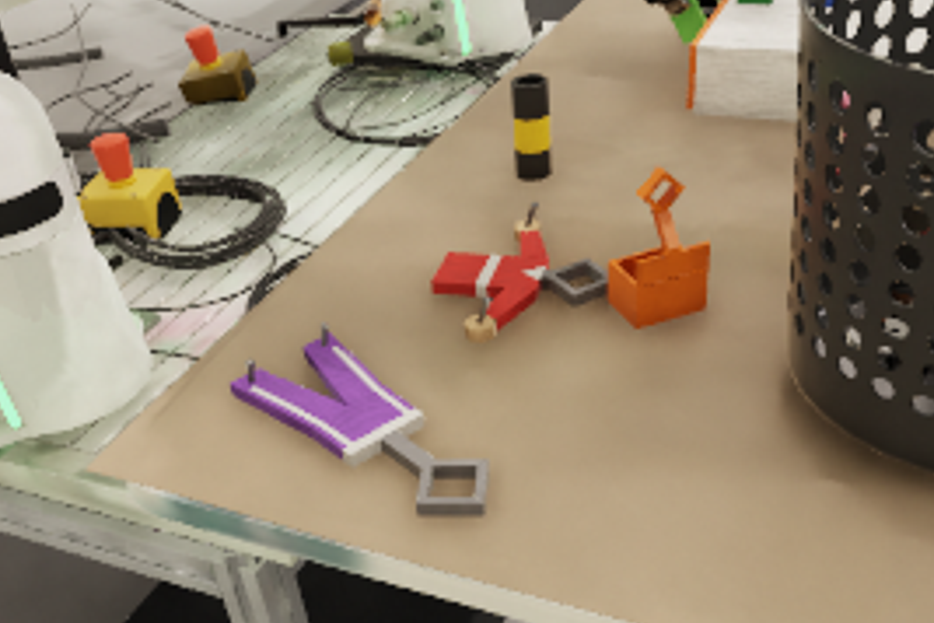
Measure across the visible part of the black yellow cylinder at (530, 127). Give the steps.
Physical size ≈ 7.4 cm
Endpoints: (528, 74), (533, 181)
Size in pixels = √((533 − 528)² + (181 − 74)²) = 107 px
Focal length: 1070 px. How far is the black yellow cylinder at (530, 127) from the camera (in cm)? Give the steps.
Distance = focal length × physical size ÷ size in pixels = 1070 × 7.4 ÷ 107 = 74.0 cm
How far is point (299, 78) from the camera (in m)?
1.433
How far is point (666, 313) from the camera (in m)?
0.620
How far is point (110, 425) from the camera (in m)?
0.848
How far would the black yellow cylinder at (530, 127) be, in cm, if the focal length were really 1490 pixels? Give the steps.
Distance = focal length × physical size ÷ size in pixels = 1490 × 7.4 ÷ 107 = 103.0 cm
